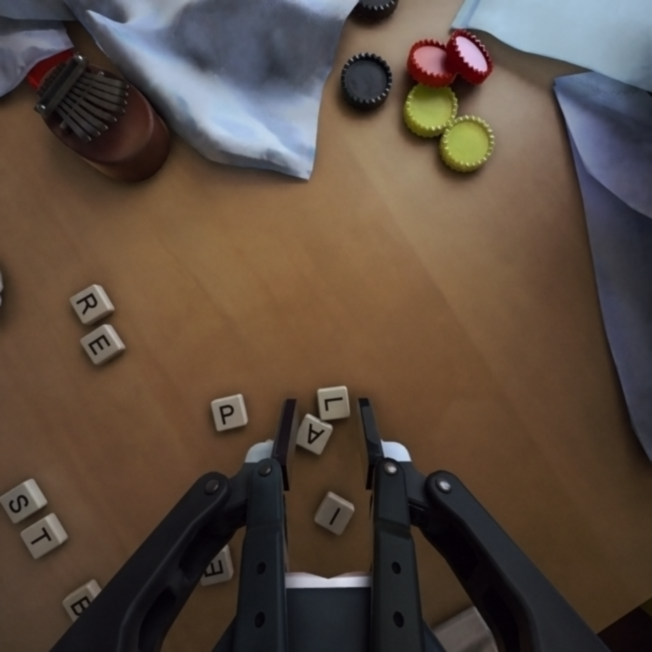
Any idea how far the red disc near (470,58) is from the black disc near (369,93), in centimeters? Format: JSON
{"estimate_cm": 6.3}

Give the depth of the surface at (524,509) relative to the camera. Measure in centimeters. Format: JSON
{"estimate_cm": 14.7}

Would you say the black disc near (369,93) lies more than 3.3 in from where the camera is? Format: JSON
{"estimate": true}

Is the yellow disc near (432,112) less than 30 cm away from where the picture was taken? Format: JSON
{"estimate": true}

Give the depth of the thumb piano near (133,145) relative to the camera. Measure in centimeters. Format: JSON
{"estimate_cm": 13.1}

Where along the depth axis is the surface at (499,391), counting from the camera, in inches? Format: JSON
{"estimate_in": 5.8}

